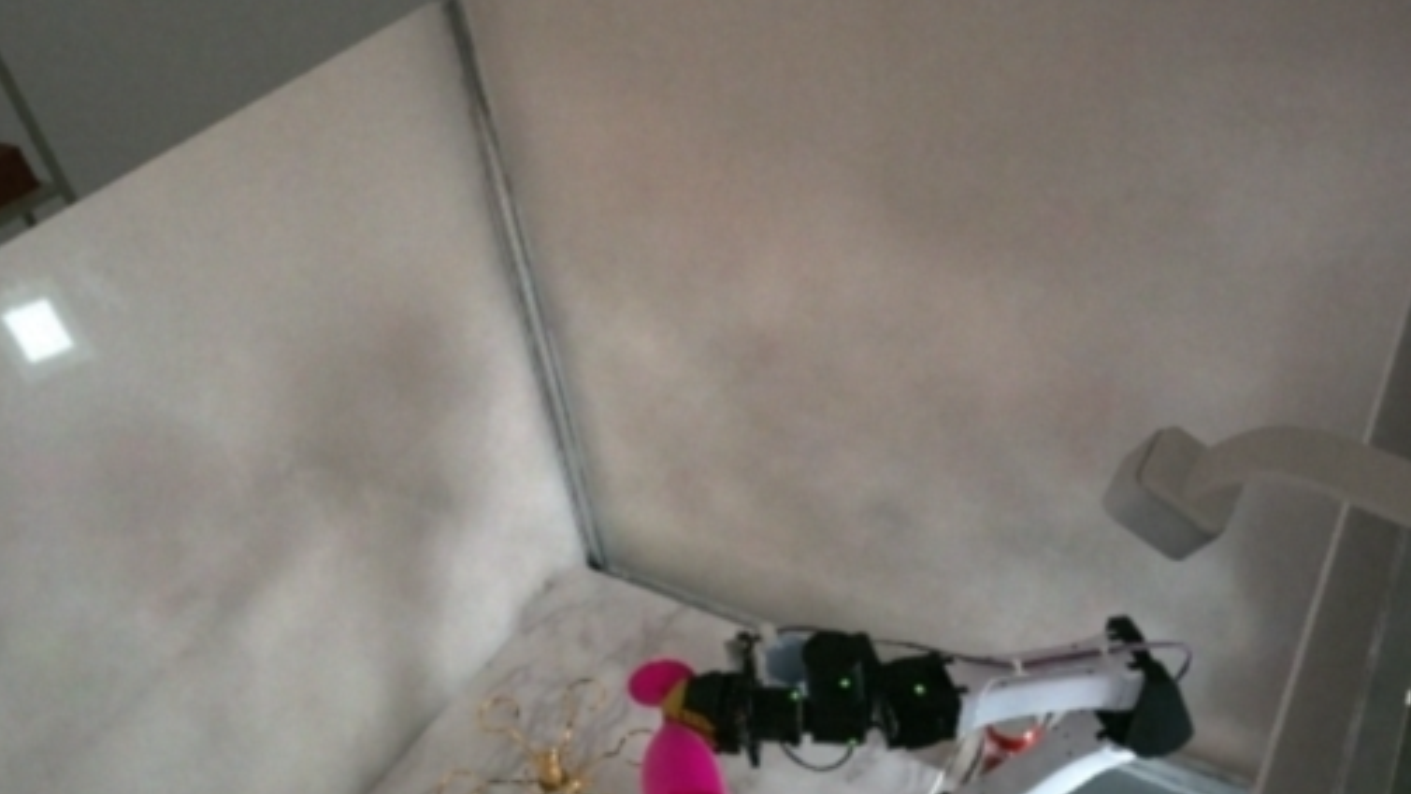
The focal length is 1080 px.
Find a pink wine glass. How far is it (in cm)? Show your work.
Pixel: (688, 775)
Endpoints: (639, 782), (720, 774)
Apparent span = √((720 − 639)² + (782 − 774)²) = 81 px
Physical span ≈ 7.9 cm
Distance from the camera = focal length × physical span / apparent span = 1080 × 7.9 / 81 = 105.3 cm
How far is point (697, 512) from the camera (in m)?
1.71
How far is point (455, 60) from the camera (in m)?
1.36
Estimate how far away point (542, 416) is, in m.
1.72
